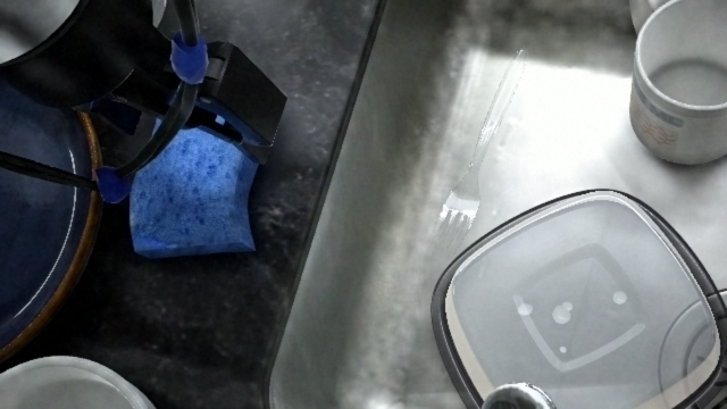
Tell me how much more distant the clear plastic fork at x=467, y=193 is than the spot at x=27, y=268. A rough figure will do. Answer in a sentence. The depth of the clear plastic fork at x=467, y=193 exceeds that of the spot at x=27, y=268 by 11 cm.
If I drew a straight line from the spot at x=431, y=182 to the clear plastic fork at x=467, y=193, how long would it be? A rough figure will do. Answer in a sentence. The vector from the spot at x=431, y=182 to the clear plastic fork at x=467, y=193 has a length of 3 cm.
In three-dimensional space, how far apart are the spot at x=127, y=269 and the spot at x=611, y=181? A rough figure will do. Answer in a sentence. The straight-line distance between the spot at x=127, y=269 and the spot at x=611, y=181 is 34 cm.
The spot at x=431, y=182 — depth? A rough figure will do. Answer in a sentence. The distance from the camera to the spot at x=431, y=182 is 65 cm.
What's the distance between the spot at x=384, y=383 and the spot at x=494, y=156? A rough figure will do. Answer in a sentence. Taking depth into account, the spot at x=384, y=383 and the spot at x=494, y=156 are 19 cm apart.
